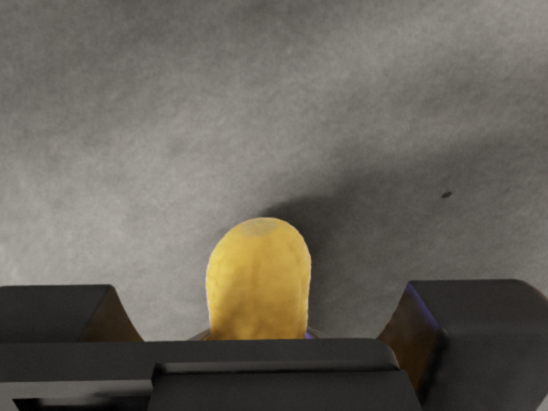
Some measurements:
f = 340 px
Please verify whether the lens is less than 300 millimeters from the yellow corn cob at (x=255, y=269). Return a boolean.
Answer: True
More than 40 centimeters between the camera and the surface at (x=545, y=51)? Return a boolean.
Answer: False
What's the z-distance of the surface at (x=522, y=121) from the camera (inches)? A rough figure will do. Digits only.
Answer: 6
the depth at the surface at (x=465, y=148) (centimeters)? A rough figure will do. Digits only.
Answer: 16
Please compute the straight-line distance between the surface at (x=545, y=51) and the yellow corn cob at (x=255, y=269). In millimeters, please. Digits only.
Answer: 157
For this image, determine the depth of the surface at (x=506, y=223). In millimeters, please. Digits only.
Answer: 171
